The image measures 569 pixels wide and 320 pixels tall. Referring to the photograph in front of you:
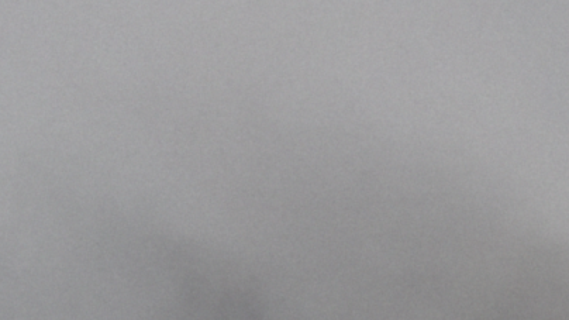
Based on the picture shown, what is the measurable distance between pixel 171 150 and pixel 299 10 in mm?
28

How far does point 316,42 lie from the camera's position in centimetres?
13.4

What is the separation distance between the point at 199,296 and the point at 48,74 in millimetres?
42

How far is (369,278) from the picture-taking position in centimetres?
14.6

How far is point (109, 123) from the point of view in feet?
0.450

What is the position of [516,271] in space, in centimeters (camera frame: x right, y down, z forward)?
(3.6, 1.7, 14.5)

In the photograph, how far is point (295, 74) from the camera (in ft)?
0.443

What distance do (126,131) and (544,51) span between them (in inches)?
2.41

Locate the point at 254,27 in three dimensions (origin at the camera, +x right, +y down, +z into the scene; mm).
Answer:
(-4, -19, 133)

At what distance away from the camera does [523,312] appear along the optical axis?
14.8cm

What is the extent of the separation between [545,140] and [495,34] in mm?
18

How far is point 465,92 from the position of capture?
13.6 cm

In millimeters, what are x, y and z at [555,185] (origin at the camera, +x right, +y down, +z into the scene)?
(40, 4, 141)

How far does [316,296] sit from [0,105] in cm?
5.6

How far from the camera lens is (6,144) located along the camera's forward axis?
13.8 cm

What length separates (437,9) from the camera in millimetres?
132

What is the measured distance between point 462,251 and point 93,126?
59 millimetres

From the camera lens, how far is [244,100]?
0.136m
